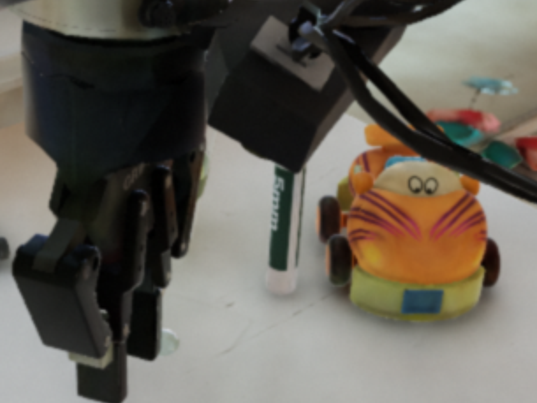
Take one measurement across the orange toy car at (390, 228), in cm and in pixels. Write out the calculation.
True span ≈ 11.1 cm
Opposite edges: (330, 195), (492, 285)
Span in the image = √((492 − 330)² + (285 − 195)²) = 185 px
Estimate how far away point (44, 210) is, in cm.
75.2
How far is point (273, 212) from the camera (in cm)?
67.1
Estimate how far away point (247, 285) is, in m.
0.705
